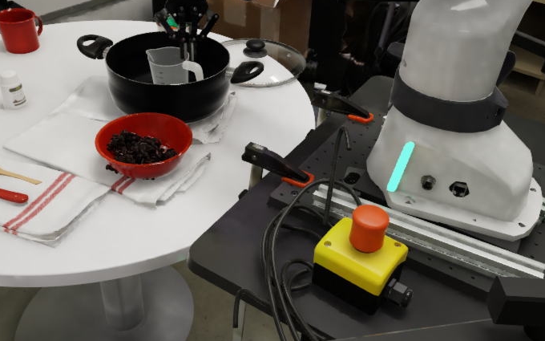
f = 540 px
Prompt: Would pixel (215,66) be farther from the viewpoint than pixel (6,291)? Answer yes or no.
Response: No

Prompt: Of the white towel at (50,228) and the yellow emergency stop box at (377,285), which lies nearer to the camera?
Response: yellow emergency stop box

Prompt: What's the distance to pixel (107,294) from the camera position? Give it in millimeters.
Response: 1378

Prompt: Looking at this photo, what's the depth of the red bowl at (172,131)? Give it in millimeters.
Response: 959

